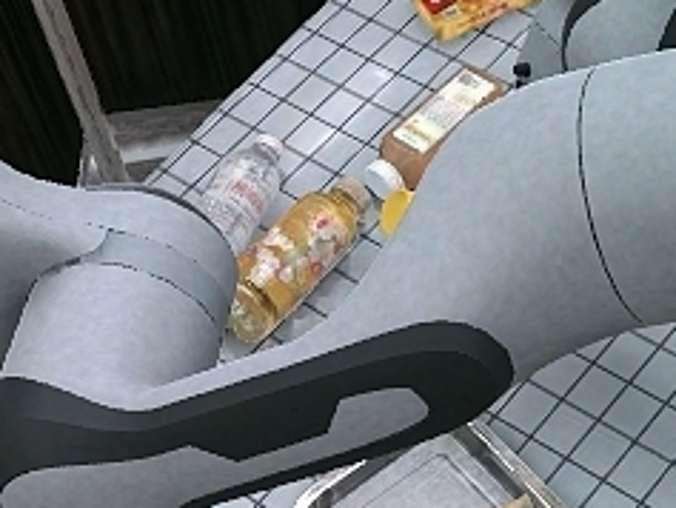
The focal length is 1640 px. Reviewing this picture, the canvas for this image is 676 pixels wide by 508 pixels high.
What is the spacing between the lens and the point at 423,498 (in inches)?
54.81

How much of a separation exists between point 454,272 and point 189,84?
192.7 cm

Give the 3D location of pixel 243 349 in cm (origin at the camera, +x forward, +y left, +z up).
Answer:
(153.0, 8.8, -8.9)

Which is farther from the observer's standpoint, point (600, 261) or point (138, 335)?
point (138, 335)

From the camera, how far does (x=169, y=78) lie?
2.52 meters

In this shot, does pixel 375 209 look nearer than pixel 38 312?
No

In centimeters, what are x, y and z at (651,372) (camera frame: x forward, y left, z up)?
(144.4, -27.6, -10.4)

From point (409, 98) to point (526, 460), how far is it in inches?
18.09

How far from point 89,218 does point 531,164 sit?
0.760 ft

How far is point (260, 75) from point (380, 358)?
1135 millimetres

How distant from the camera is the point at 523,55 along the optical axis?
1.24 metres

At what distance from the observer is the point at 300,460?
697 mm

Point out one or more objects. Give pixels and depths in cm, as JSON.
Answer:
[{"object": "yellow drink bottle", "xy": [263, 292], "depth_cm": 149.1}]

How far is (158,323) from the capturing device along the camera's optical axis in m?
0.75

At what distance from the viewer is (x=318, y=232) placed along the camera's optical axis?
1524mm

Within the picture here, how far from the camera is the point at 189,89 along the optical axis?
2548mm

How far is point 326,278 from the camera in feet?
5.15
